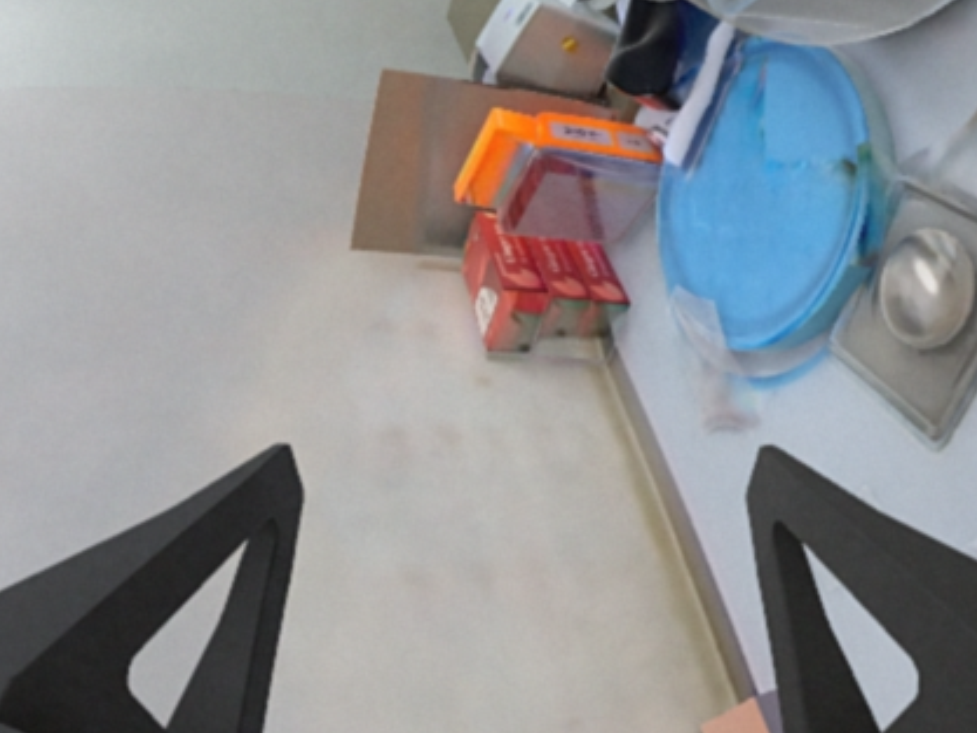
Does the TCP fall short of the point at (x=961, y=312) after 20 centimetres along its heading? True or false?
true
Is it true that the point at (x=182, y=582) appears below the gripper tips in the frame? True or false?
True.
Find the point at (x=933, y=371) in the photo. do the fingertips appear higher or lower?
The fingertips are lower in the photo.
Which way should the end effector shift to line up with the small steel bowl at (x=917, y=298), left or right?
The small steel bowl at (x=917, y=298) is positioned to the gripper's right.
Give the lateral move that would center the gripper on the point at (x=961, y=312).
I need to move sideways to line up with the point at (x=961, y=312), and the move is 12.4 inches to the right.
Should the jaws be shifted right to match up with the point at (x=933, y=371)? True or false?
true
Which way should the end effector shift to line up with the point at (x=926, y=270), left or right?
Relative to my fingers, the point at (x=926, y=270) is on my right.
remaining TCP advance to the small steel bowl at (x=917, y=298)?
The along-axis distance from the fingertips to the small steel bowl at (x=917, y=298) works out to 11.7 inches.
